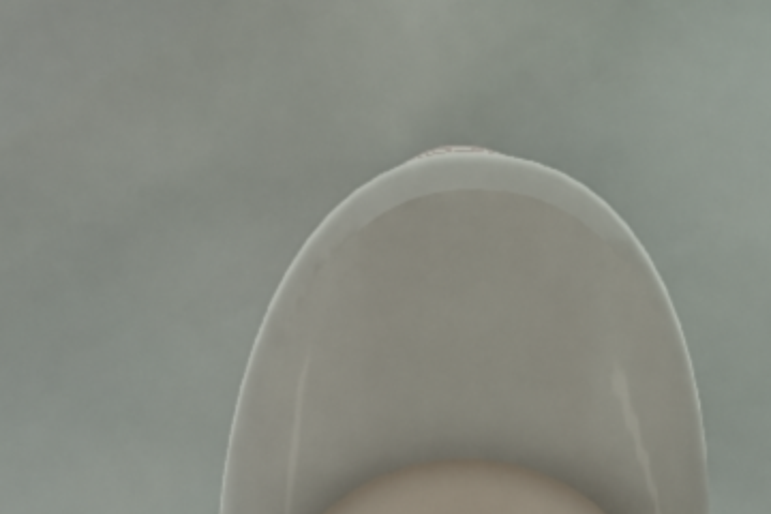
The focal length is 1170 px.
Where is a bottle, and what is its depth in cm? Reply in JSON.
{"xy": [579, 375], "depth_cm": 8.5}
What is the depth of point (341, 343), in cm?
8.4
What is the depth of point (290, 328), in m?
0.085
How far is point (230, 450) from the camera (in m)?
0.090
